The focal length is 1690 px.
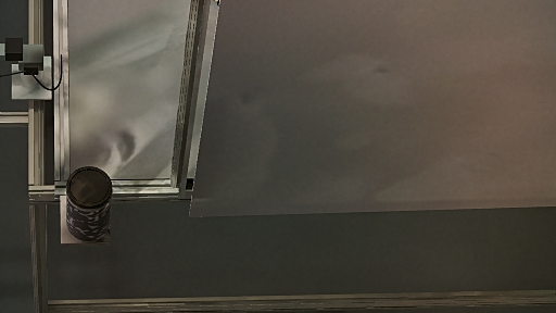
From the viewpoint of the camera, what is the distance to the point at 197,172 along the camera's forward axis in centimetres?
322.6

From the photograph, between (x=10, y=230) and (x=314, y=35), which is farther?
(x=10, y=230)

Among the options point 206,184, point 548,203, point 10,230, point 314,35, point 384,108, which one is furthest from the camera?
point 10,230

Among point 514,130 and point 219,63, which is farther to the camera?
point 514,130

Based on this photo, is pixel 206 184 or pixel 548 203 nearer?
pixel 206 184

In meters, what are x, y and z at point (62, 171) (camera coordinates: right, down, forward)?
(-0.427, 0.029, 3.343)

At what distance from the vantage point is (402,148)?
3.21m

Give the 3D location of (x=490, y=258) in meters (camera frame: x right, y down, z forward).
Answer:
(0.530, 0.254, 4.215)

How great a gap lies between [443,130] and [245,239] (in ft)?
3.62

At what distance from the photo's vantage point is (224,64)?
287.5 centimetres

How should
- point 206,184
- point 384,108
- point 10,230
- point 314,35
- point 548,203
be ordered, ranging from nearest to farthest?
point 314,35 → point 384,108 → point 206,184 → point 548,203 → point 10,230

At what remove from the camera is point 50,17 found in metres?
3.60

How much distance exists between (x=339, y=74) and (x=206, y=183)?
0.45 m

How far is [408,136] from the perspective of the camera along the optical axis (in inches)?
124.84

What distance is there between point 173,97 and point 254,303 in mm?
687

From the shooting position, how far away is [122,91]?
343.7 centimetres

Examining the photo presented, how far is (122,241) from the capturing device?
162.45 inches

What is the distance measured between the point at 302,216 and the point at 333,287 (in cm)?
20.3

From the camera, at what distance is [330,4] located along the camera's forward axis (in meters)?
2.74

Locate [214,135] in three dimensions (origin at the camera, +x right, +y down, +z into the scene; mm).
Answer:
(-117, -39, 3099)

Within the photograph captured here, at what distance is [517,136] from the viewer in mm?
3210

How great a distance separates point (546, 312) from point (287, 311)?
67.4 centimetres

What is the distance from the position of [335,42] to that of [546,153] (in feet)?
2.10
